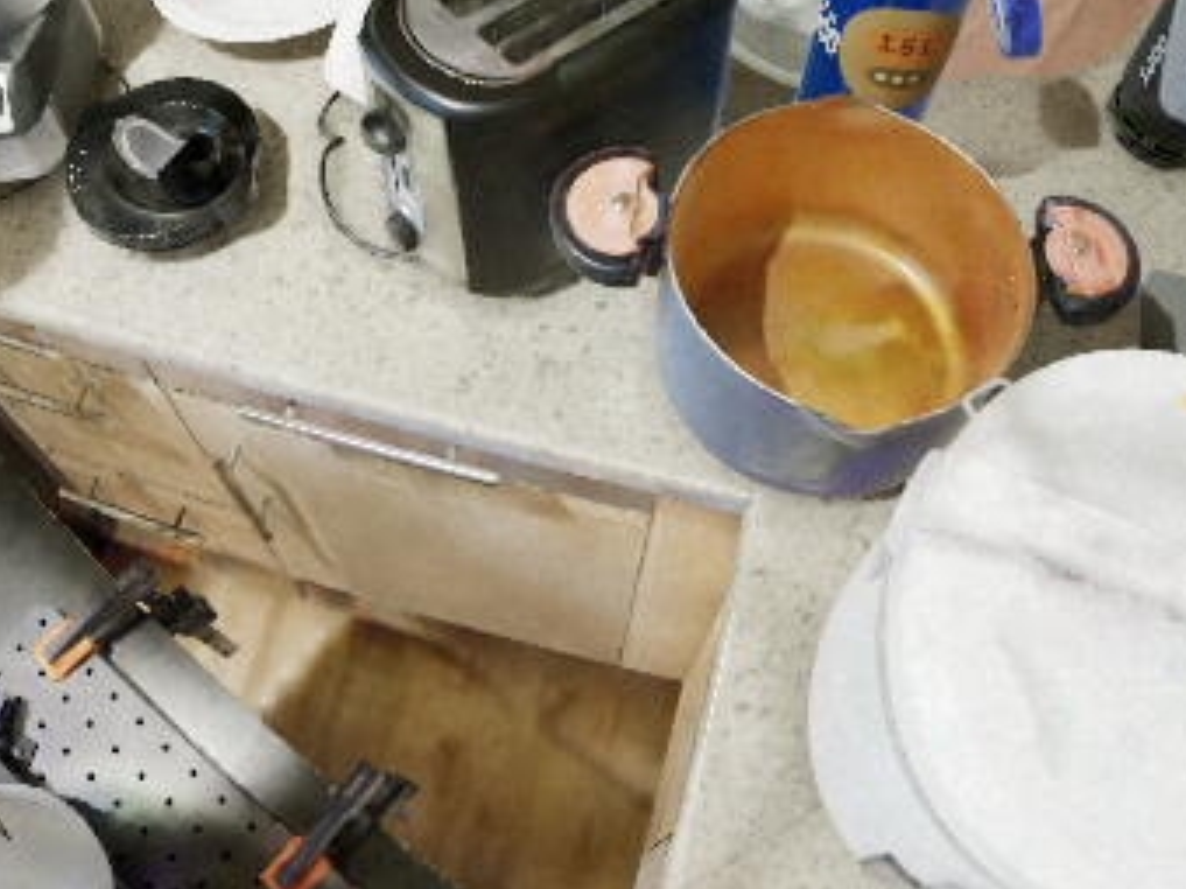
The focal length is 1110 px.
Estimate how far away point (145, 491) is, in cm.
118.0
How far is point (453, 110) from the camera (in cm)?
59.6
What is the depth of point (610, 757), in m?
1.368
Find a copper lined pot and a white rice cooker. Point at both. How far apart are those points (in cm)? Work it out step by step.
Copper lined pot: pixel (792, 320), depth ≈ 75.8 cm
White rice cooker: pixel (1107, 537), depth ≈ 41.2 cm
Gap across the image ≈ 12.3 cm
Depth gap = 75.8 − 41.2 = 34.6 cm
Distance = √(gap across the image² + depth gap²) = √(12.3² + 34.6²) = 36.7 cm
